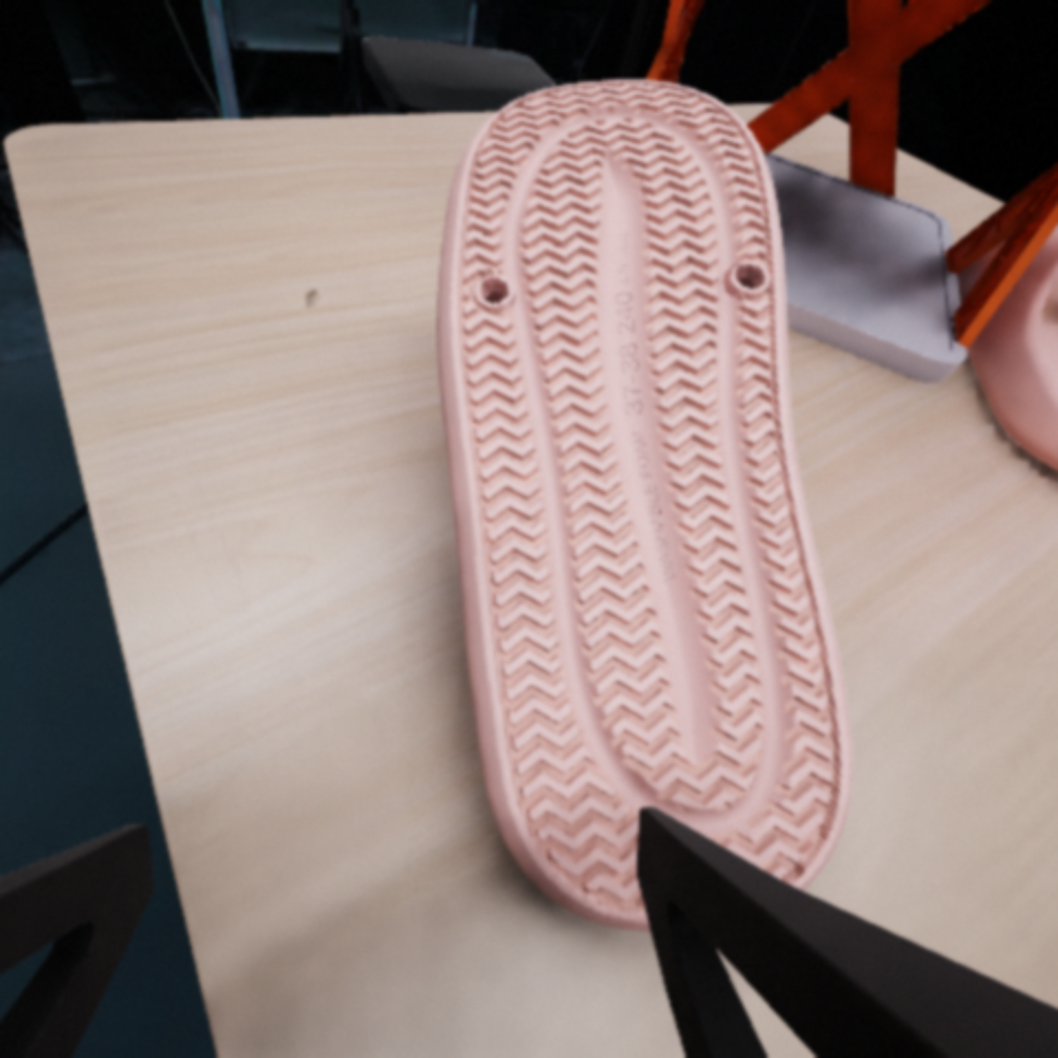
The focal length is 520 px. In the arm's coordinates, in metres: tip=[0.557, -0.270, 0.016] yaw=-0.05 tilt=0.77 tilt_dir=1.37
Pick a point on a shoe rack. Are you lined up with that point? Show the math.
Shoe rack: at (847, 287)
Where the gripper would land, going straight down: (390, 861)
Offset right in the image: about 0.259 m
Offset up in the image: about 0.309 m
Image right, in the arm's axes = (cos(yaw), sin(yaw)) = (cos(-0.05), sin(-0.05)) = (0.999, -0.050)
Image up, in the arm's axes = (-sin(yaw), cos(yaw)) = (0.050, 0.999)
Move = offset right * image right + offset up * image up = 0.259 * (0.999, -0.050) + 0.309 * (0.050, 0.999) = (0.274, 0.296) m
Goal = tip + move = (0.557, -0.270) + (0.274, 0.296) = (0.831, 0.026) m
Distance to move = sqrt(0.274^2 + 0.296^2) = 0.403 m
Lined up (within 0.02 m)? 0.403 >= 0.02, so no
